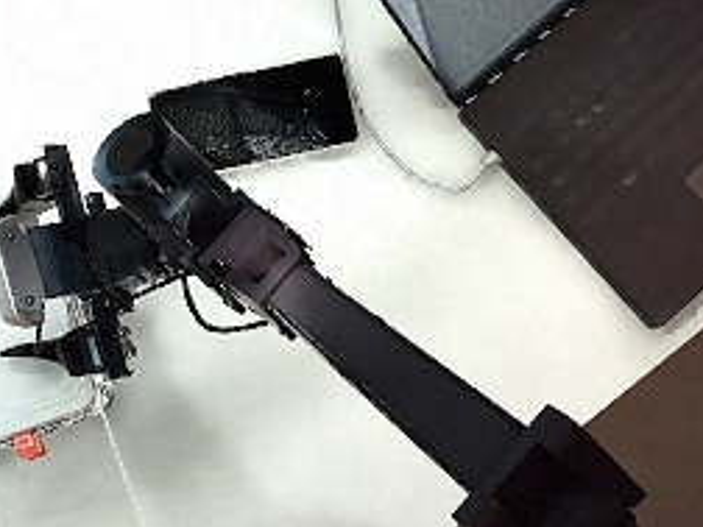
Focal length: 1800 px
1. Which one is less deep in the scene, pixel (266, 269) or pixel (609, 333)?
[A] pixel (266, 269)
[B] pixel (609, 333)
[A]
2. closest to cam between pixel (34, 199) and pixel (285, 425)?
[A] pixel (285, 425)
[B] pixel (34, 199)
[B]
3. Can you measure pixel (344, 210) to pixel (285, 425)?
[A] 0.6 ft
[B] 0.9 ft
[A]
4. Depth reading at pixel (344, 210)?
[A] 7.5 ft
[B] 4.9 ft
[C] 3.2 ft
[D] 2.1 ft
[B]
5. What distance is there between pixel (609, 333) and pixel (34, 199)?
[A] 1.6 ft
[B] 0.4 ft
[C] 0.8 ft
[A]
